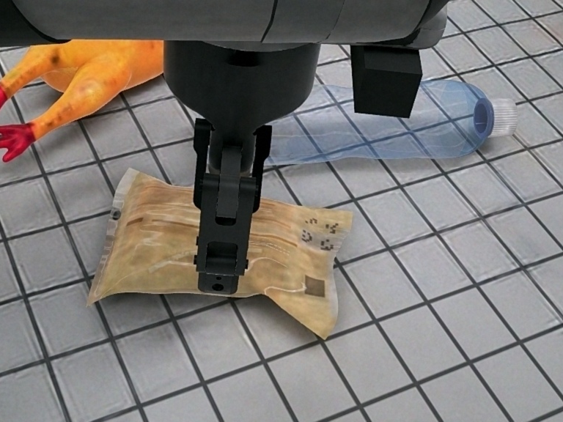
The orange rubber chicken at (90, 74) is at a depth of 56.5 cm.
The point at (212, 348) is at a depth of 49.2 cm.
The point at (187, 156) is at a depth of 59.6 cm.
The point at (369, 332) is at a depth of 51.2 cm.
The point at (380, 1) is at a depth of 23.3 cm.
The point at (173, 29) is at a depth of 23.9 cm.
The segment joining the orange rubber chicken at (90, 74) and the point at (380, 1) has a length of 36.9 cm.
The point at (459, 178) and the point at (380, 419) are 21.2 cm apart.
